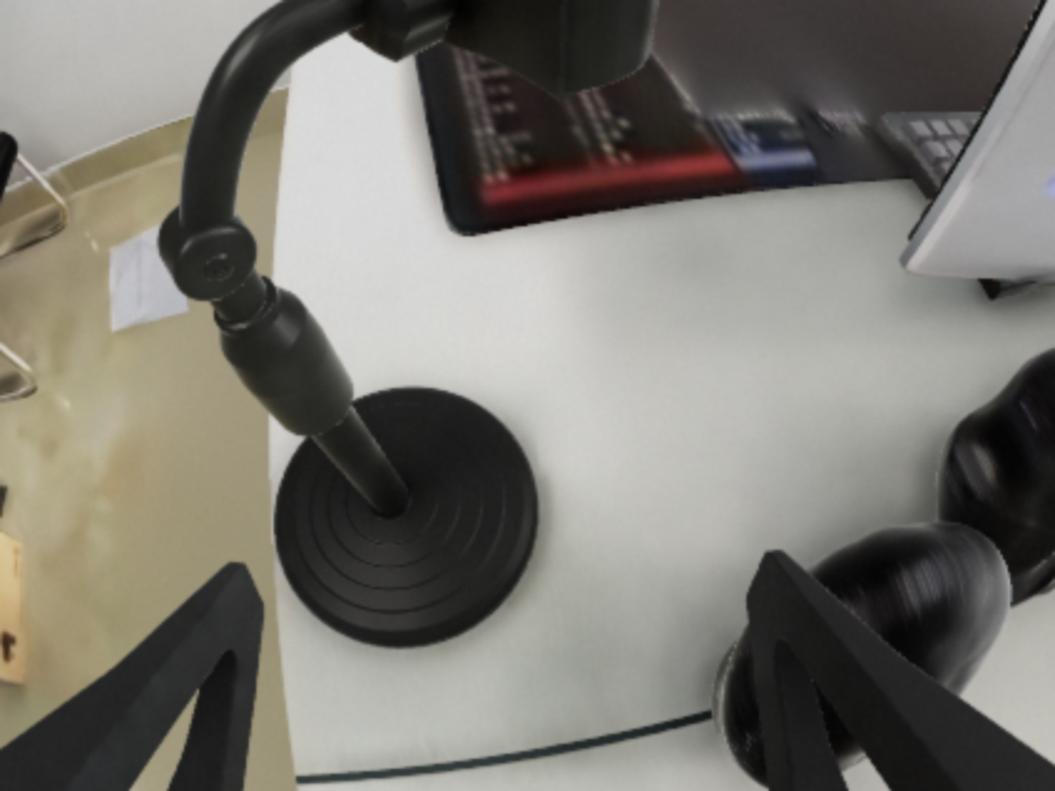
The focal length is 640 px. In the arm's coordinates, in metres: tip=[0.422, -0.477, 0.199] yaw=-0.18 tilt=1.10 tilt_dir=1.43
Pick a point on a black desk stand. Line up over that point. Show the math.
Black desk stand: pixel (461, 503)
Where the gripper would land: (535, 650)
Offset right in the picture ≈ -0.027 m
Offset up in the picture ≈ 0.055 m
Picture right, in the arm's axes = (cos(yaw), sin(yaw)) = (cos(-0.18), sin(-0.18)) = (0.984, -0.179)
Picture up, in the arm's axes = (-sin(yaw), cos(yaw)) = (0.179, 0.984)
Move = offset right × picture right + offset up × picture up = -0.027 × (0.984, -0.179) + 0.055 × (0.179, 0.984) = (-0.017, 0.059) m
New position = tip + move = (0.422, -0.477) + (-0.017, 0.059) = (0.405, -0.418) m
Distance to move = √((-0.017)² + 0.059²) = 0.061 m
Lined up to begin with (within 0.02 m)? 0.061 ≥ 0.02, so no
